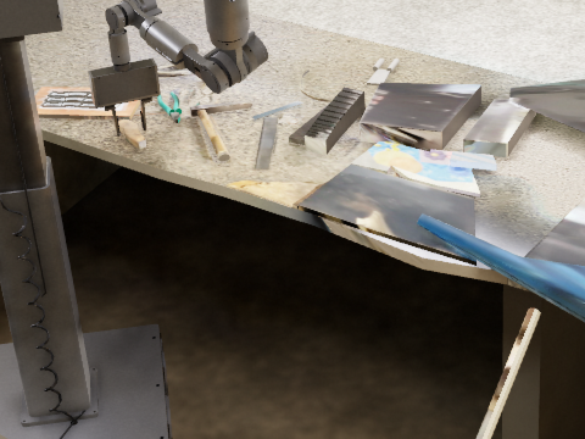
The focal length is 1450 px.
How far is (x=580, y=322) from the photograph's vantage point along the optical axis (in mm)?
3584

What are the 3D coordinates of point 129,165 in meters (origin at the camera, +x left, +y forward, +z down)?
(0.400, 3.568, -0.133)

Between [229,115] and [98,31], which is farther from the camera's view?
[98,31]

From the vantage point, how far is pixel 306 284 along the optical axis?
464.9 cm

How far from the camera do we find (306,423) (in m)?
4.068

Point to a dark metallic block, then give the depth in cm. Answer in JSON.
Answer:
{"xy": [408, 123], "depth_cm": 349.2}

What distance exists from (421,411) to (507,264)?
1193 millimetres

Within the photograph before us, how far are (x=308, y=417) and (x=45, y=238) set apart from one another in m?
1.161

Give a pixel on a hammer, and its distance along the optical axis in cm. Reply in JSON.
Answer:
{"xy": [210, 129], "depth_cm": 361.0}

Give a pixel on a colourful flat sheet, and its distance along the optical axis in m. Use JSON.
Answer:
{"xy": [413, 167], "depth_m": 3.401}

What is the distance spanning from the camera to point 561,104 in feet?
11.539

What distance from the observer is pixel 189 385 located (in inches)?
167.25

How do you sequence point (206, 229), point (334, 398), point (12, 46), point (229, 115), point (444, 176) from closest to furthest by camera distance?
point (12, 46) < point (444, 176) < point (229, 115) < point (334, 398) < point (206, 229)

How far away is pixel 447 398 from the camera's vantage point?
4121 millimetres

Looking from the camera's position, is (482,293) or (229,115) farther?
(482,293)

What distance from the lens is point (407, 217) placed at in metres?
3.213

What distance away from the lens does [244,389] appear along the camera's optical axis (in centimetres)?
421.6

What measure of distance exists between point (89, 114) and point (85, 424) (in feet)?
2.667

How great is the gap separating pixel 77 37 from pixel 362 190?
125.8 cm

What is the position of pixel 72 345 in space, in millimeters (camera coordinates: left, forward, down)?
(516, 3399, 296)
